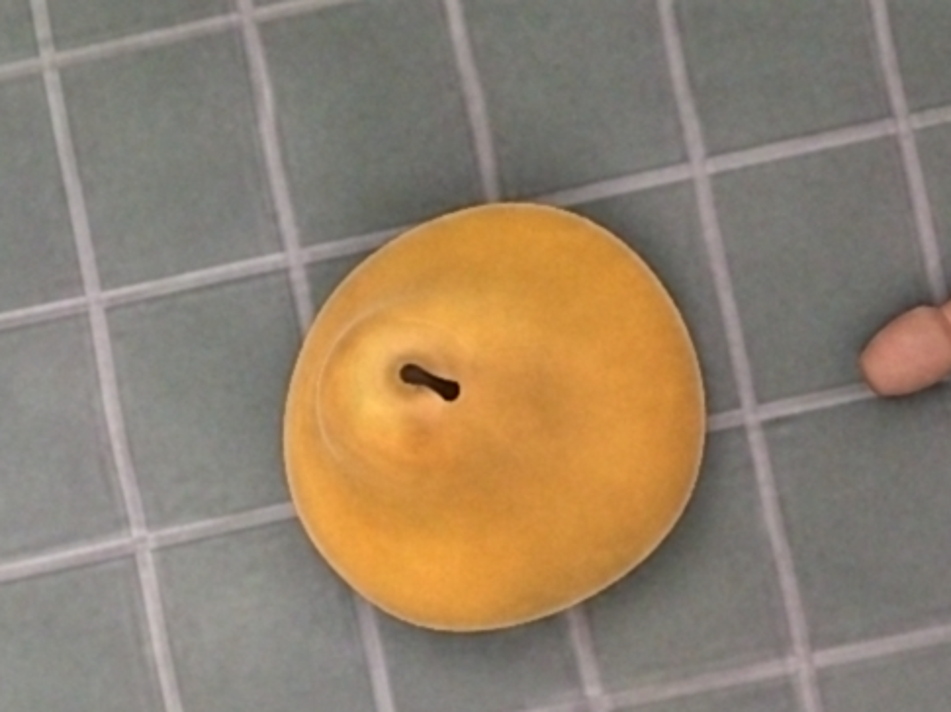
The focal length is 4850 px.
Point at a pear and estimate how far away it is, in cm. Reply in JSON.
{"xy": [445, 482], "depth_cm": 84.5}
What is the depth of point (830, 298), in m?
0.918
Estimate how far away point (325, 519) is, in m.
0.875
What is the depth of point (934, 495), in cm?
91.1
